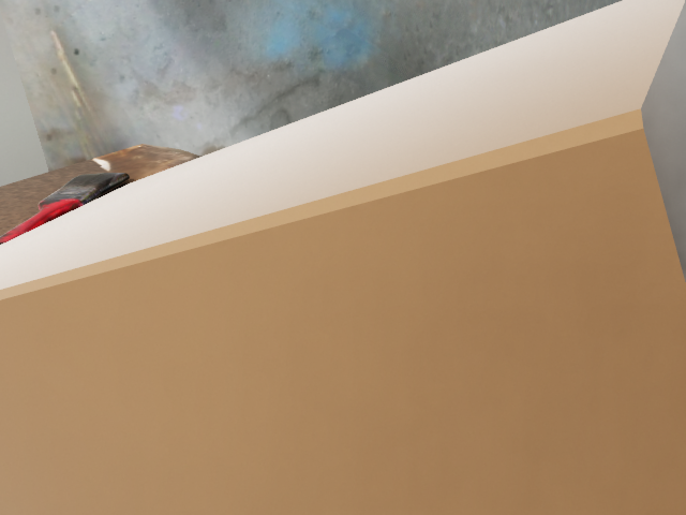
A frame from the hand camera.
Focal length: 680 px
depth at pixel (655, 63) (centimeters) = 11
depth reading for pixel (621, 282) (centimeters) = 9
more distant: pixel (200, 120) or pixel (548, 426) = pixel (200, 120)
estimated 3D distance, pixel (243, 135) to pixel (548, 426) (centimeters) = 107
